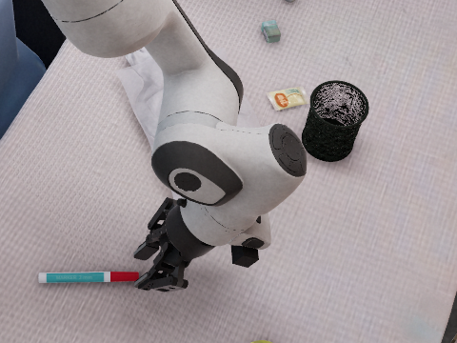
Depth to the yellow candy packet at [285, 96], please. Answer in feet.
5.3
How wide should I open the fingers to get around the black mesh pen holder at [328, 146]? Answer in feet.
0.3
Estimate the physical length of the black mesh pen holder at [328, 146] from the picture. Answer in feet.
0.4
